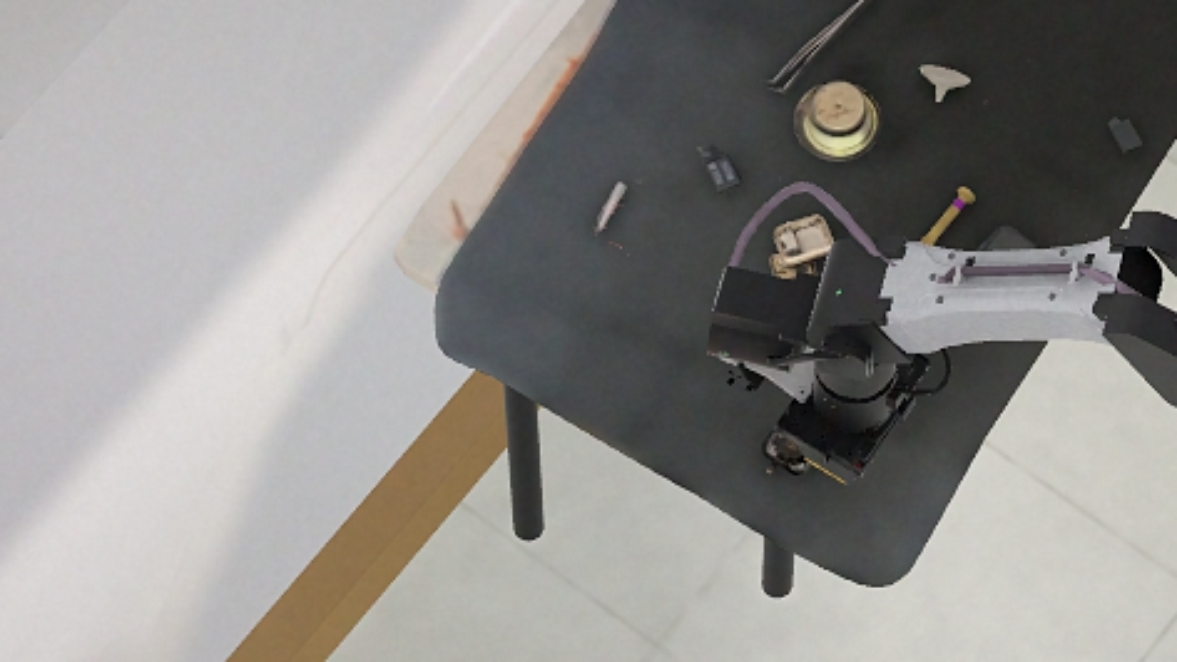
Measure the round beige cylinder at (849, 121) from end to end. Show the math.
Actual span ≈ 6.3 cm
Edge pixels: (794, 121), (880, 121)
Apparent span = 880 − 794 = 86 px
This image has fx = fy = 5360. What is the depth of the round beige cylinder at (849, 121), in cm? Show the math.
Distance from the camera = focal length × actual span ÷ apparent span = 5360 × 6.3 ÷ 86 = 392.7 cm
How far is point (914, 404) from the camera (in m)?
3.759
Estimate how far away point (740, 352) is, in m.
3.644
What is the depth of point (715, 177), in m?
3.942
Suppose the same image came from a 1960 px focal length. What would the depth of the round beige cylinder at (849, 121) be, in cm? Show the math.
Distance from the camera = focal length × actual span ÷ apparent span = 1960 × 6.3 ÷ 86 = 143.6 cm
